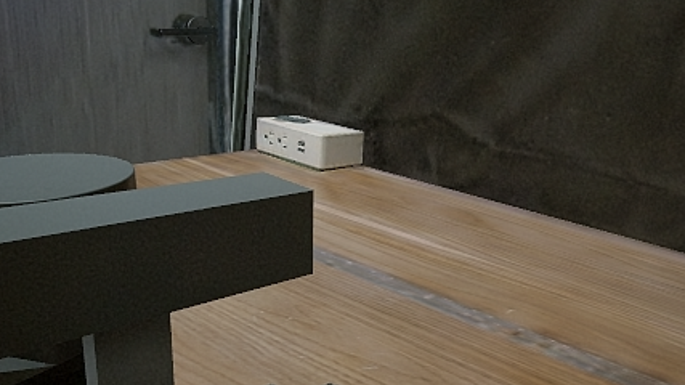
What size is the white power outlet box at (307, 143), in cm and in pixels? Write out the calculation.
True size ≈ 15.3 cm
Endpoints: (256, 131), (362, 156)
Size in pixels = √((362 - 256)² + (156 - 131)²) = 109 px
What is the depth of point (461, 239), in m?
0.653
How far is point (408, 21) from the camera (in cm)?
86.6
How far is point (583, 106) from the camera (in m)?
0.722
